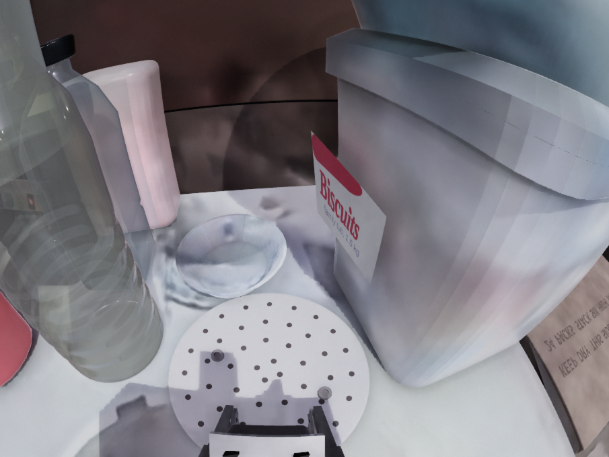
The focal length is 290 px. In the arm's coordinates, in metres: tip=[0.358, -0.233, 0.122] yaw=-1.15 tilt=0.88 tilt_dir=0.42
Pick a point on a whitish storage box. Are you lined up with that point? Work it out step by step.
Whitish storage box: pixel (403, 185)
Where the gripper would land if lowered vertically: (274, 437)
Error right in the image ≈ 0.075 m
Error up in the image ≈ 0.097 m
Image right, in the arm's axes = (cos(yaw), sin(yaw)) = (cos(-1.15), sin(-1.15)) = (0.408, -0.913)
Image up, in the arm's axes = (-sin(yaw), cos(yaw)) = (0.913, 0.408)
Move = error right * image right + error up * image up = 0.075 * (0.408, -0.913) + 0.097 * (0.913, 0.408) = (0.119, -0.029) m
Target = tip + move = (0.358, -0.233) + (0.119, -0.029) = (0.477, -0.262) m
Length of the move = sqrt(0.119^2 + (-0.029)^2) = 0.122 m
Lined up (within 0.02 m)? 0.122 >= 0.02, so no
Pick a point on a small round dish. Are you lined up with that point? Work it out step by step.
Small round dish: pixel (232, 268)
Where the gripper would land if lowered vertically: (274, 437)
Error right in the image ≈ -0.046 m
Error up in the image ≈ 0.172 m
Image right, in the arm's axes = (cos(yaw), sin(yaw)) = (cos(-1.15), sin(-1.15)) = (0.408, -0.913)
Image up, in the arm's axes = (-sin(yaw), cos(yaw)) = (0.913, 0.408)
Move = error right * image right + error up * image up = -0.046 * (0.408, -0.913) + 0.172 * (0.913, 0.408) = (0.138, 0.112) m
Target = tip + move = (0.358, -0.233) + (0.138, 0.112) = (0.496, -0.121) m
Length of the move = sqrt(0.138^2 + 0.112^2) = 0.178 m
Lined up (within 0.02 m)? 0.178 >= 0.02, so no
